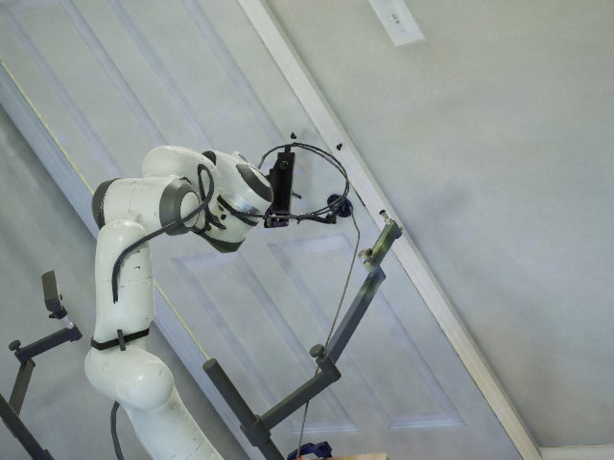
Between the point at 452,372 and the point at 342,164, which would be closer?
the point at 342,164

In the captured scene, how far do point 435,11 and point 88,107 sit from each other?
1.092 meters

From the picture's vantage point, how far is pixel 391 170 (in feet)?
13.573

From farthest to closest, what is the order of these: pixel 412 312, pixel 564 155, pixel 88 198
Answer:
pixel 88 198, pixel 412 312, pixel 564 155

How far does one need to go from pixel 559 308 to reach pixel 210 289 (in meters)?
1.004

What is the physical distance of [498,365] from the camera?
4.387m

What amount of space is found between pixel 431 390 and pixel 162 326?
2.576 feet

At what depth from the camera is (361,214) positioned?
4.283m

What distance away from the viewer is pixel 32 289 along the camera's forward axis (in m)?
4.670

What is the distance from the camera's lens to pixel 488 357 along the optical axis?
14.389ft

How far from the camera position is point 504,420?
449.5 centimetres

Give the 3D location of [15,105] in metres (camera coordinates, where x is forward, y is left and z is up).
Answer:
(4.651, 0.720, 0.307)

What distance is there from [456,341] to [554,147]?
0.711 metres

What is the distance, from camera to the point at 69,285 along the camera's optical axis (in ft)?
15.614

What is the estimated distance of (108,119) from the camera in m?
4.514

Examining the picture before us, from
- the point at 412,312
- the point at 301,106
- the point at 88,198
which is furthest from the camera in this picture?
the point at 88,198

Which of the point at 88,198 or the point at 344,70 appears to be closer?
the point at 344,70

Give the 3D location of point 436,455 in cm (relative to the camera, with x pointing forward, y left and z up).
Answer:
(473.9, -32.8, -57.0)

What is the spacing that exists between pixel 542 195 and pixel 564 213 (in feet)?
0.199

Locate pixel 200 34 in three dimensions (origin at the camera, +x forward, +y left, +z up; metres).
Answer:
(4.158, 0.234, 0.432)

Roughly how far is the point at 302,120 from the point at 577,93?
0.705m

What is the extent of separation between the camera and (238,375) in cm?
494.3

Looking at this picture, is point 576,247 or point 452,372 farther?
point 452,372
